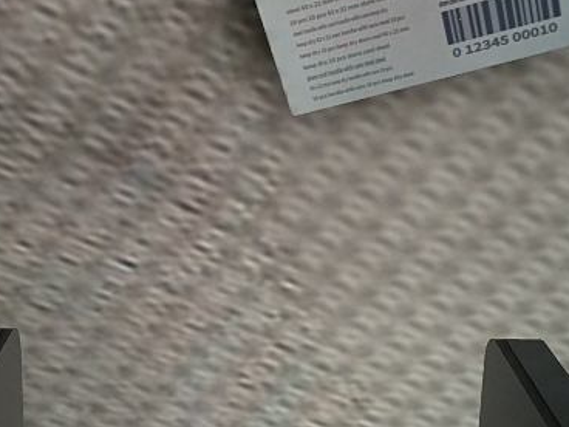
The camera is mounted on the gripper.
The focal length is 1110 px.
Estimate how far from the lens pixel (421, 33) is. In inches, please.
8.0 inches

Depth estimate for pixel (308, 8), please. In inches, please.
7.8 inches

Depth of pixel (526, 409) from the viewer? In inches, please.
5.3 inches

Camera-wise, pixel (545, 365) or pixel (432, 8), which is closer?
pixel (545, 365)

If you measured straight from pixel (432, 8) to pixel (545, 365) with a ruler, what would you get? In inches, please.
3.2 inches

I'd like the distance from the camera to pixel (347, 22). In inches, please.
7.9 inches

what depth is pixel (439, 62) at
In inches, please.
8.2 inches

